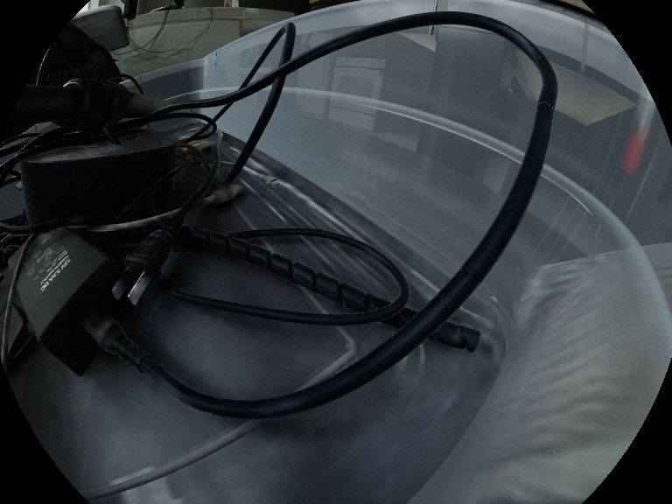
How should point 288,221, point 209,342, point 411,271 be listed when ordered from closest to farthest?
1. point 209,342
2. point 411,271
3. point 288,221

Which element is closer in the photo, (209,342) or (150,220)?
(209,342)

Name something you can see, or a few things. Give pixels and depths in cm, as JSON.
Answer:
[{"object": "black rod", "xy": [122, 103], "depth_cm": 9.6}, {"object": "sleeved black cord", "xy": [245, 251], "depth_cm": 11.3}]

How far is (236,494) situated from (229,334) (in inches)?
2.46

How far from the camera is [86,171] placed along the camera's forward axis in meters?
0.082

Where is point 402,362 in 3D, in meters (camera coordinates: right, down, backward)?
(0.026, 0.042, -0.084)

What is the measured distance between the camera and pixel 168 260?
11.7cm

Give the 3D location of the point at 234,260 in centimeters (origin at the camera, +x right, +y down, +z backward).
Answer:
(-5.4, 0.4, -12.1)

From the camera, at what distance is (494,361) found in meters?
0.071

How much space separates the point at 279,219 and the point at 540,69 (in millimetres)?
154

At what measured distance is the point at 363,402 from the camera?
7.2 cm

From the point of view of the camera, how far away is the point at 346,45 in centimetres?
7.4

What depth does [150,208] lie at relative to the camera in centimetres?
12.9

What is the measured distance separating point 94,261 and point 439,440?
0.492 ft

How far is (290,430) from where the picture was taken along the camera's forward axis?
6.3 centimetres

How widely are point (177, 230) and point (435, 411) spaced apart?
0.145 m

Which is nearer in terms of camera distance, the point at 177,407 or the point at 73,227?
the point at 177,407

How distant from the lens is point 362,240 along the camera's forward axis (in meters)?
0.127
